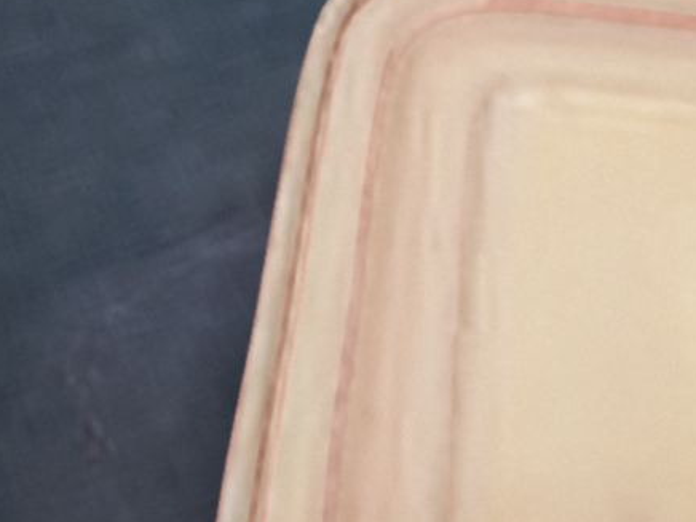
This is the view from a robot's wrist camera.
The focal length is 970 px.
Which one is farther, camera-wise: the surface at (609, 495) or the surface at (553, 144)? surface at (553, 144)
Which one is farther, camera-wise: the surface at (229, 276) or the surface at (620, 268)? surface at (229, 276)
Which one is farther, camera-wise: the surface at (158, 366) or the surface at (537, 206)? surface at (158, 366)
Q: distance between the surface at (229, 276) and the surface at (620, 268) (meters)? 0.107
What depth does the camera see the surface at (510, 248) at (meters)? 0.189
